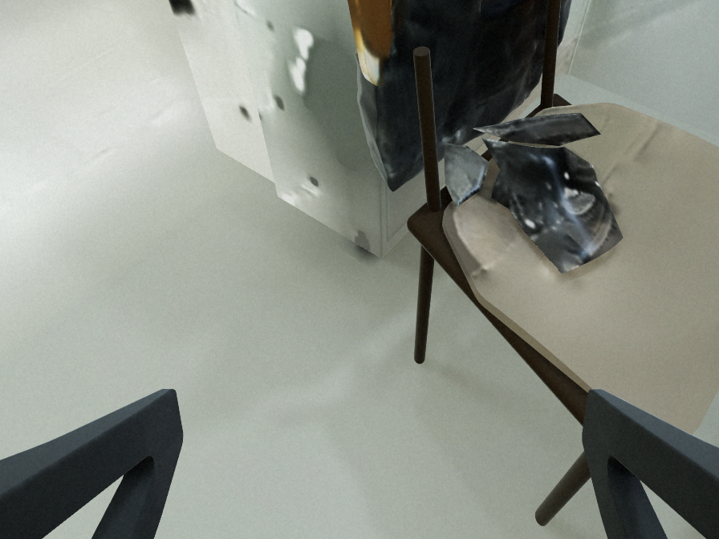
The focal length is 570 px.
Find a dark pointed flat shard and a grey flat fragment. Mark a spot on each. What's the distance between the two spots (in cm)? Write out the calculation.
Dark pointed flat shard: at (528, 133), depth ≈ 79.2 cm
Grey flat fragment: at (465, 185), depth ≈ 79.5 cm
Gap in the image plane ≈ 11.3 cm
Depth gap = 79.5 − 79.2 = 0.3 cm
Distance = √(gap in the image plane² + depth gap²) = √(11.3² + 0.3²) = 11.3 cm
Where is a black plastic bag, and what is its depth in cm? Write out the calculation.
Position in the image: (564, 190)
Opposite edges: (505, 141), (607, 251)
Apparent size = √((607 − 505)² + (251 − 141)²) = 150 px
Physical size ≈ 19.9 cm
Depth = focal length × physical size / apparent size = 570 × 19.9 / 150 = 75.6 cm
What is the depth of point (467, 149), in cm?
82.5
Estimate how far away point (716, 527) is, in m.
0.077
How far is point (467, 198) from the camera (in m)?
0.786
